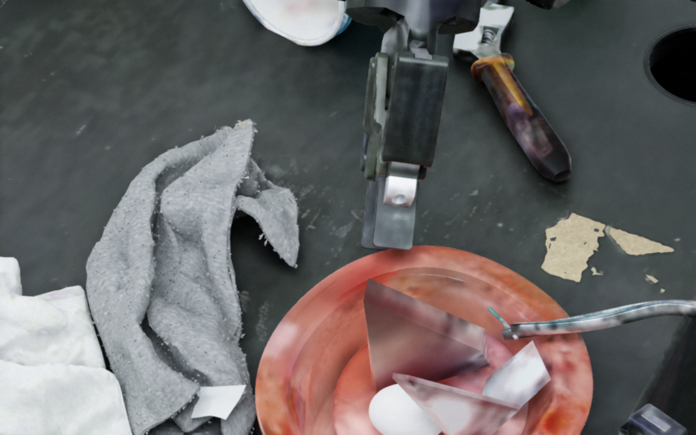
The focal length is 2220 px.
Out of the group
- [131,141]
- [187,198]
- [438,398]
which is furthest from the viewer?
[131,141]

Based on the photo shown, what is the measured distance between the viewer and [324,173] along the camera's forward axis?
4.368ft

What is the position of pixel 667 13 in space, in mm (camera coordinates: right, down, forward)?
(206, -131, 1426)

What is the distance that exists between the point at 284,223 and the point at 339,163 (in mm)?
87

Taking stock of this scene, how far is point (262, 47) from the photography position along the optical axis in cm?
141.3

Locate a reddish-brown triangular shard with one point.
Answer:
(441, 344)

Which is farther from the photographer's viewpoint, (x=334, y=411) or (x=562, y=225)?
(x=562, y=225)

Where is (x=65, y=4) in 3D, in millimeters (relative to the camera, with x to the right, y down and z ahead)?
(-185, -139, 1448)

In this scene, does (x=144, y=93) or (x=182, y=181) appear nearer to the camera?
(x=182, y=181)

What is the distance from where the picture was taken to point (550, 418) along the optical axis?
3.714 feet

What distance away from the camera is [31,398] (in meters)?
1.166

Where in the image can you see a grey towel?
[162, 356]

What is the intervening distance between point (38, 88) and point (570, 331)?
0.414 metres

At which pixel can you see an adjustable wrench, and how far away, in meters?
[496,26], 1.405 meters

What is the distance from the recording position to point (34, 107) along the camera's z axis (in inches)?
54.27

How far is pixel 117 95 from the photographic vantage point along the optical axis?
4.543 ft

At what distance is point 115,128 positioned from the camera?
136.3 cm

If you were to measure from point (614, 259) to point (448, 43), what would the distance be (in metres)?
0.211

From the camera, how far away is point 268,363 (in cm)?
115.6

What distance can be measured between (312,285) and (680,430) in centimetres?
25.2
